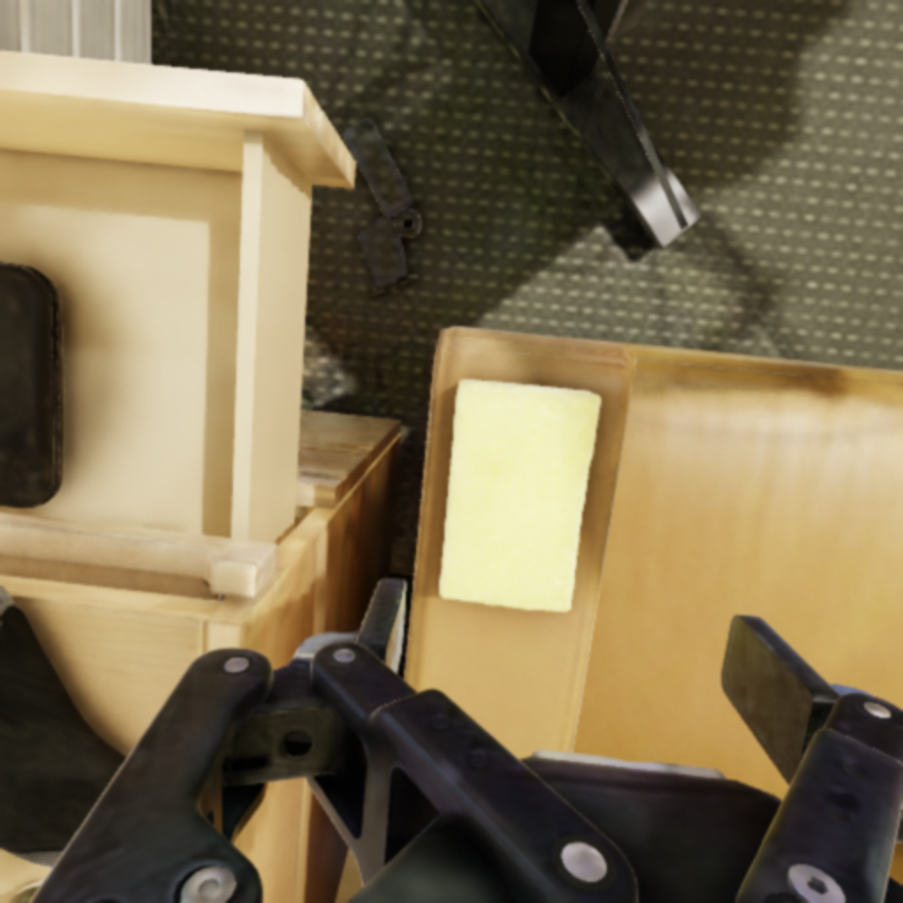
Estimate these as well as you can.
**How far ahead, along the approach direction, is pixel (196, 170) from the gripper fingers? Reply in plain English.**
Looking down the gripper's axis, the fingertips are behind pixel (196, 170) by 290 millimetres.

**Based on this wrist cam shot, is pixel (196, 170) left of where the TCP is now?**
Yes

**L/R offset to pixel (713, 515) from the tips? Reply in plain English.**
The lateral move that lines the hand up with pixel (713, 515) is 196 millimetres to the right.

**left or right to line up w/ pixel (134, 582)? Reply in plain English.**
From the hand's current position, pixel (134, 582) is to the left.

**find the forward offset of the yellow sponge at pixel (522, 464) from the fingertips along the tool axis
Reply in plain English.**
Measured along the approach axis, the fingertips are short of the yellow sponge by 122 millimetres.

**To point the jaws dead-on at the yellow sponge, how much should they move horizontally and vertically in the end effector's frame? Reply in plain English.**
Pointing the fingers straight at the yellow sponge calls for a shift of 2 millimetres to the left and 16 millimetres up.

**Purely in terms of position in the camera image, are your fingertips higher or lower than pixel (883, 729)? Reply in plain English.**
In the camera image, the fingertips appear higher than pixel (883, 729).

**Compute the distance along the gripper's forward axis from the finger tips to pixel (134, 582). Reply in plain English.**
Pixel (134, 582) lies ahead of the gripper tips, along the gripper axis, by 145 millimetres.

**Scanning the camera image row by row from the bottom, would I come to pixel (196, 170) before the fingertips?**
No.

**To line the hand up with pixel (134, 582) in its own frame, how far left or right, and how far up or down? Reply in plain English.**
Aligning the claw with pixel (134, 582) in the end effector's frame takes 219 millimetres to the left and 60 millimetres down.

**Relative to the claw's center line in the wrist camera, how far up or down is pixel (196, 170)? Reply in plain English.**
For the arm to point straight at pixel (196, 170), its up/down shift in the gripper's own frame is 199 millimetres up.

